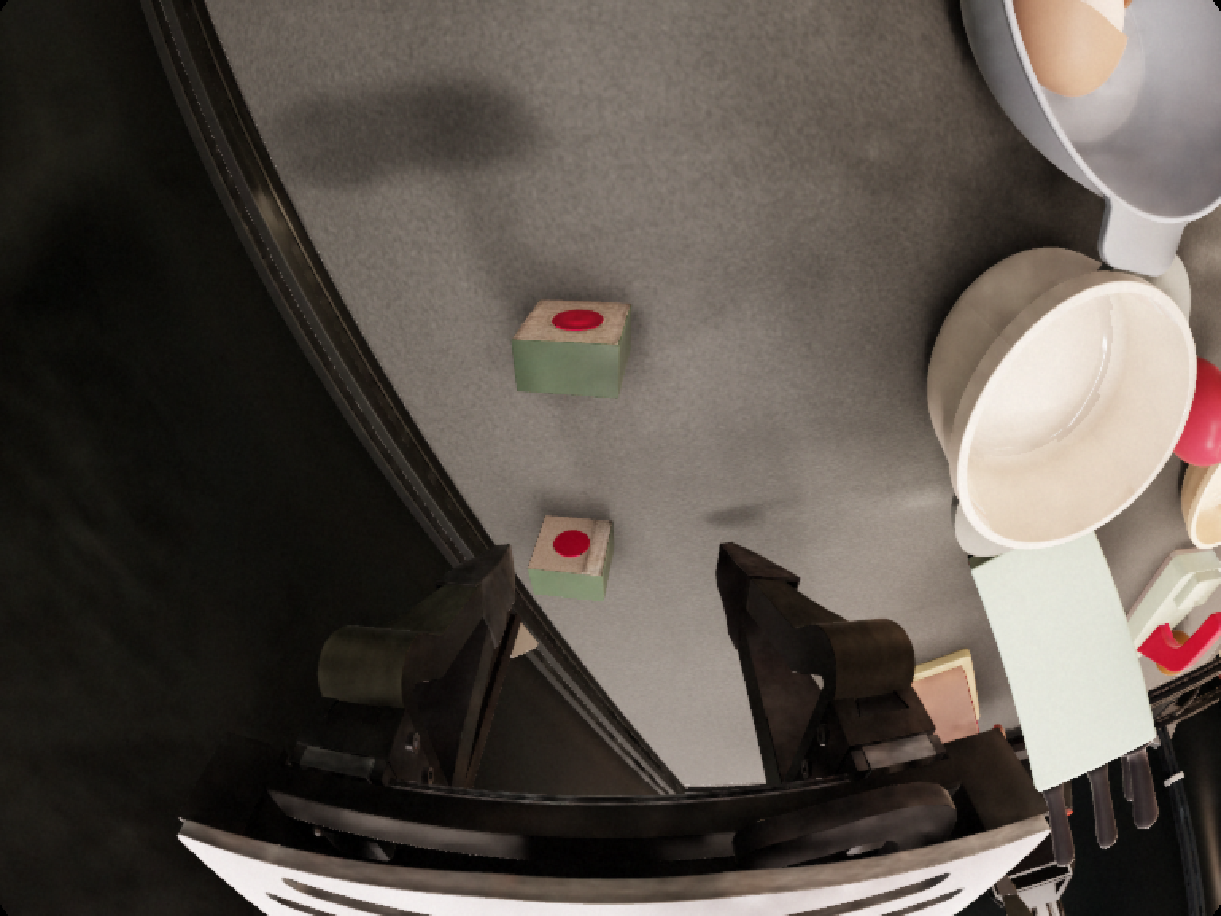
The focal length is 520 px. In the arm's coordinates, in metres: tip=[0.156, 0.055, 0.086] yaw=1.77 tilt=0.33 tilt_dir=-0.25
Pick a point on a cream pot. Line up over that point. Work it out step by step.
Cream pot: at (1107, 352)
Where the gripper would land: (642, 415)
Gap right in the image ≈ 0.211 m
Gap up in the image ≈ 0.066 m
Image right, in the arm's axes = (cos(yaw), sin(yaw)) = (cos(1.77), sin(1.77)) = (-0.198, 0.980)
Image up, in the arm's axes = (-sin(yaw), cos(yaw)) = (-0.980, -0.198)
Move = gap right × image right + gap up × image up = 0.211 × (-0.198, 0.980) + 0.066 × (-0.980, -0.198) = (-0.106, 0.194) m
New position = tip + move = (0.156, 0.055) + (-0.106, 0.194) = (0.050, 0.249) m
Length of the move = √((-0.106)² + 0.194²) = 0.221 m
Already lined up (within 0.02 m)? 0.221 ≥ 0.02, so no
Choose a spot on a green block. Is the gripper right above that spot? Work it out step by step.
Green block: at (565, 352)
Where the gripper would land: (642, 415)
Gap right in the image ≈ -0.023 m
Gap up in the image ≈ 0.048 m
Image right, in the arm's axes = (cos(yaw), sin(yaw)) = (cos(1.77), sin(1.77)) = (-0.198, 0.980)
Image up, in the arm's axes = (-sin(yaw), cos(yaw)) = (-0.980, -0.198)
Move = gap right × image right + gap up × image up = -0.023 × (-0.198, 0.980) + 0.048 × (-0.980, -0.198) = (-0.042, -0.032) m
New position = tip + move = (0.156, 0.055) + (-0.042, -0.032) = (0.114, 0.023) m
Length of the move = √((-0.042)² + (-0.032)²) = 0.053 m
Lined up (within 0.02 m)? 0.053 ≥ 0.02, so no
